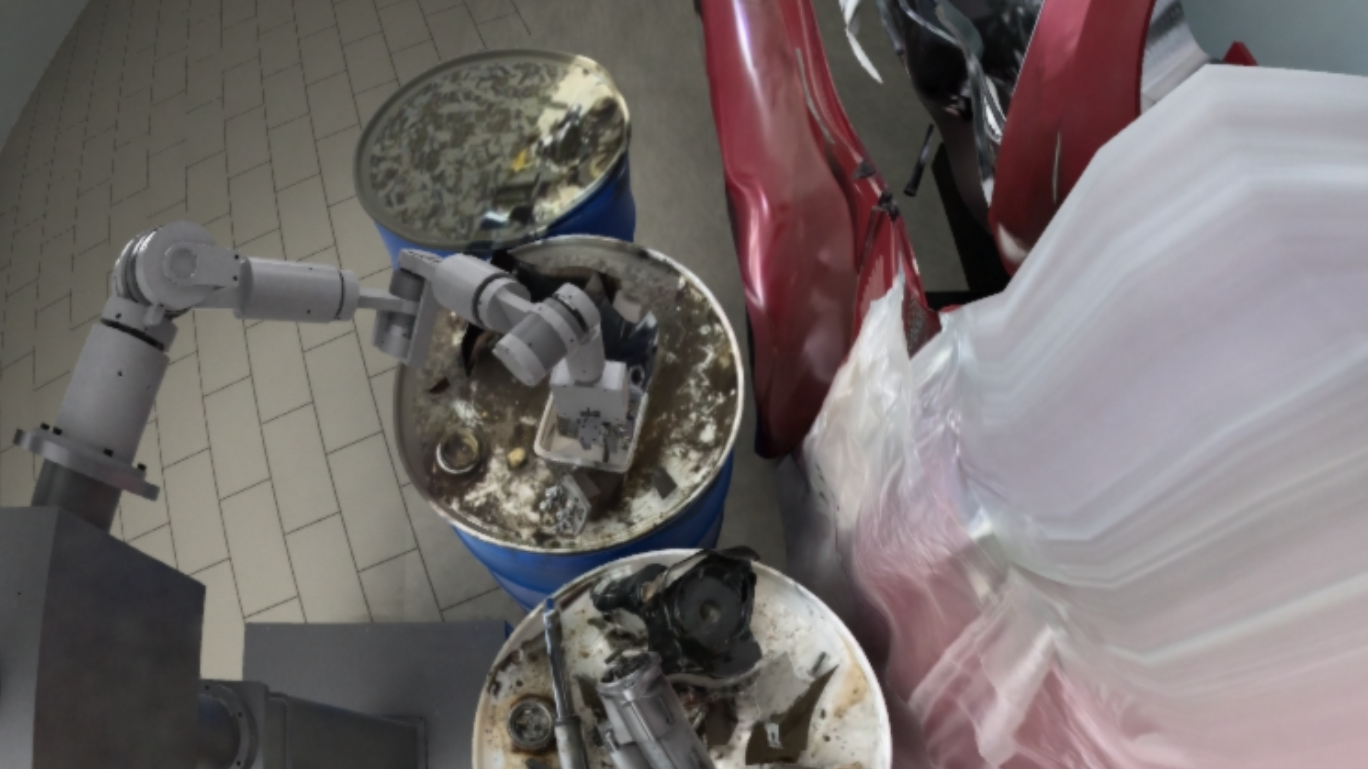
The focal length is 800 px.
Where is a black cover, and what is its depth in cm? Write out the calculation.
Location: (711, 630)
Edge pixels: (674, 563), (676, 678)
Size in pixels = √((676 - 674)² + (678 - 563)²) = 115 px
Physical size ≈ 15.9 cm
Distance = focal length × physical size / size in pixels = 800 × 15.9 / 115 = 110.6 cm
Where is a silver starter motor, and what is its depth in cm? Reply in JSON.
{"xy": [665, 738], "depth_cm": 96.0}
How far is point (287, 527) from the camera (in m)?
2.040
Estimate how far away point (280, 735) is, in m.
0.895
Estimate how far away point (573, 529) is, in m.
1.162
